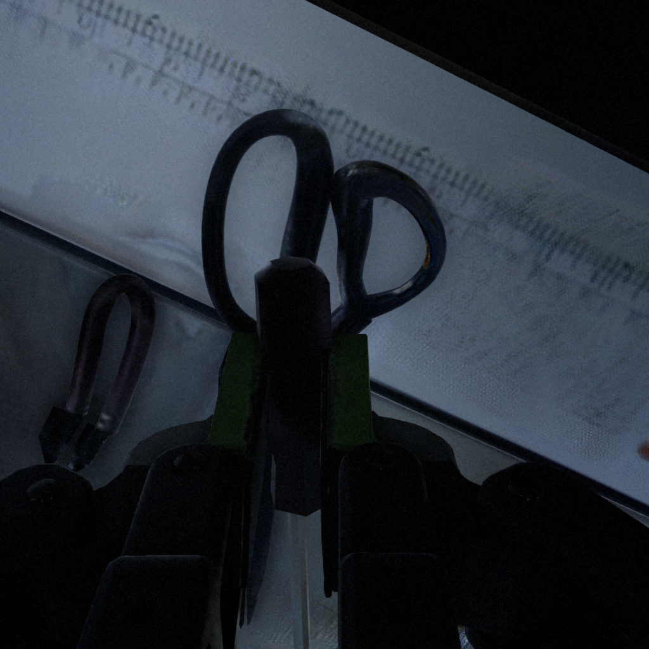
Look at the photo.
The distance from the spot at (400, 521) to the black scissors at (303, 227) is 17.9 cm.
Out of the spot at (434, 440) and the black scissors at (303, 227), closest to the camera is the spot at (434, 440).
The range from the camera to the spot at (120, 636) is 7.0 cm.
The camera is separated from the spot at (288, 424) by 14.0 cm.
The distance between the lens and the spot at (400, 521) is 9.0 cm.
